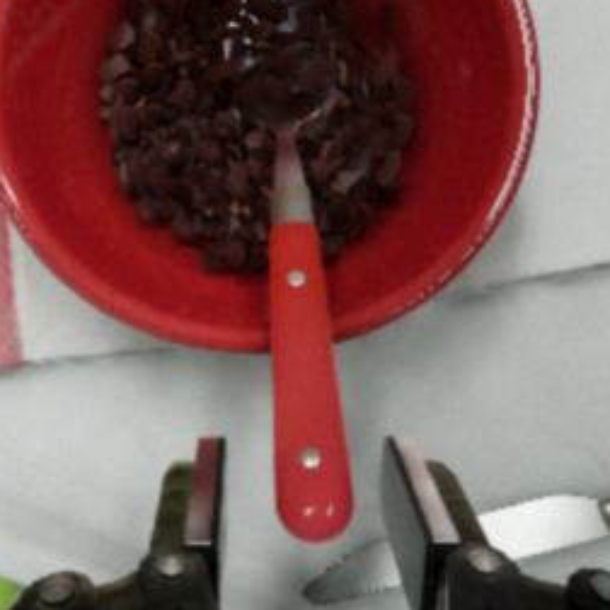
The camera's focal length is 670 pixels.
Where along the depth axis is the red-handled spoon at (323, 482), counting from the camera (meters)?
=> 0.150 meters
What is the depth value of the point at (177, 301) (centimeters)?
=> 19.3 centimeters
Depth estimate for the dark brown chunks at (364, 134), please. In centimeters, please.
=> 22.9 centimeters
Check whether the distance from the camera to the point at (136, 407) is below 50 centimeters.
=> yes
